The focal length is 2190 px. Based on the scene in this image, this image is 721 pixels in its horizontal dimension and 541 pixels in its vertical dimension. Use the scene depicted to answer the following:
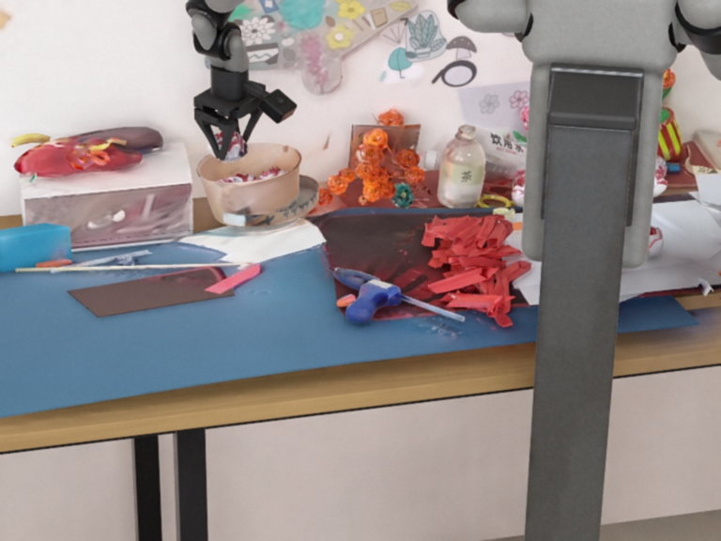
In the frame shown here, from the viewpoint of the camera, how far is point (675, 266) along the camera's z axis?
3.206m

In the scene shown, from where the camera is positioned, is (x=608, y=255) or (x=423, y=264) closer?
(x=608, y=255)

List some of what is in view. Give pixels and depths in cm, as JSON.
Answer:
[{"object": "blue box", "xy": [38, 246], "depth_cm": 321.5}, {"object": "pink strip", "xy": [216, 288], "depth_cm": 313.6}]

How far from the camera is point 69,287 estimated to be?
10.408 feet

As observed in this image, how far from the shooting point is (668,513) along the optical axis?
13.172 ft

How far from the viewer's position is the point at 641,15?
2743 mm

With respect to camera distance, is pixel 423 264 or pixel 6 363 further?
pixel 423 264

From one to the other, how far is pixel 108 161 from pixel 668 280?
33.48 inches

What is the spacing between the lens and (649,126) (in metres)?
2.810

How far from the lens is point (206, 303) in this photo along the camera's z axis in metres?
3.108

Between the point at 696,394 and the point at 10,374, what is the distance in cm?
142.1

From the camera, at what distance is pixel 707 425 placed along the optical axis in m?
3.938

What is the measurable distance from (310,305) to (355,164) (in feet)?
1.348

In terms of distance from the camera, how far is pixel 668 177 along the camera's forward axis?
3515 mm

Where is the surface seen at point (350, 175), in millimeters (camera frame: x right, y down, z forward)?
(-15, -148, 3388)

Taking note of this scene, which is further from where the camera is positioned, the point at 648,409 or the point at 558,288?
the point at 648,409

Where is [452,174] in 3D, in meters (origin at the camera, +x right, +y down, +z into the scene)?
(0.142, -0.148, 3.362)

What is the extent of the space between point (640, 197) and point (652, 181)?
0.086ft
